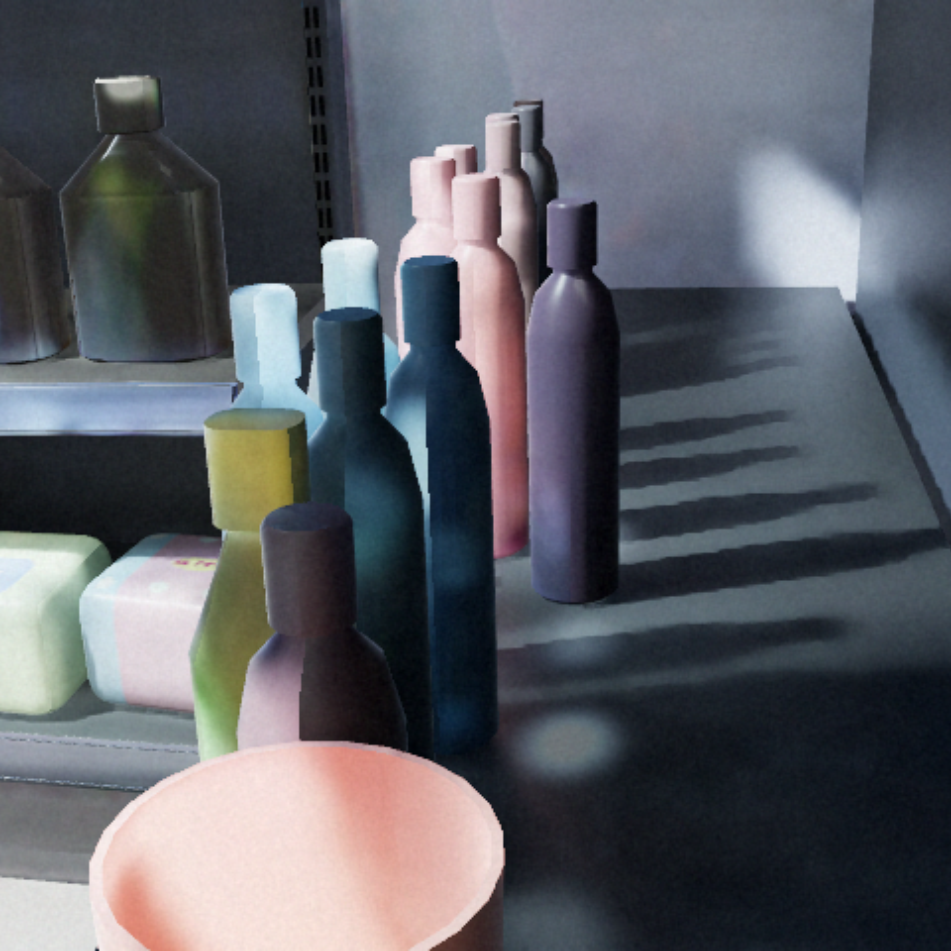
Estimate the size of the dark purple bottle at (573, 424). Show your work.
Real size ~ 19.1 cm
Edges: (573, 198), (573, 605)
Size in pixels = 605 - 198 = 407 px
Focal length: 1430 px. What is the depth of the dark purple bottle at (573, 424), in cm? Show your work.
Distance = focal length * real size / size in pixels = 1430 * 19.1 / 407 = 67.1 cm
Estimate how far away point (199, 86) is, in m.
1.294
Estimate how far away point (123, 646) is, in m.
1.105
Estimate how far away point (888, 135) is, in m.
1.072
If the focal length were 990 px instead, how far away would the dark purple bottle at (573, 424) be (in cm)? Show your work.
Distance = focal length * real size / size in pixels = 990 * 19.1 / 407 = 46.5 cm
